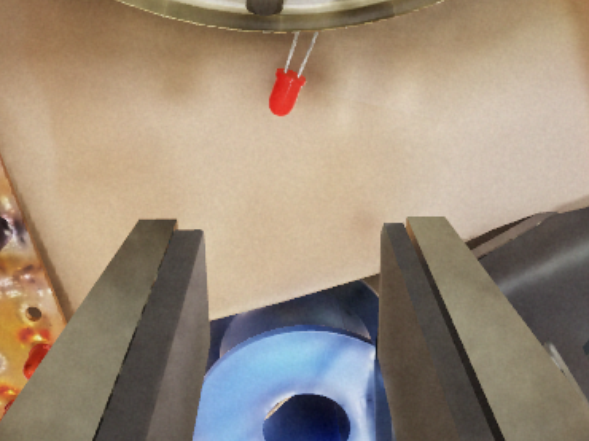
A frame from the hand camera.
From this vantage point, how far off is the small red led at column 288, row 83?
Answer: 12.7 centimeters
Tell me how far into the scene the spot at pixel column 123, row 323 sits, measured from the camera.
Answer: 5.4 centimeters
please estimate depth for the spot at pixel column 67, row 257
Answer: 15.0 centimeters
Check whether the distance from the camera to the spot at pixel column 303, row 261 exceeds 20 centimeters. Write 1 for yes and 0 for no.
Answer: 0
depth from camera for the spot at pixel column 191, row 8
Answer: 11.5 centimeters
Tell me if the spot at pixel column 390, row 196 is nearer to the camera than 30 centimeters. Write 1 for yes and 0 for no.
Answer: 1
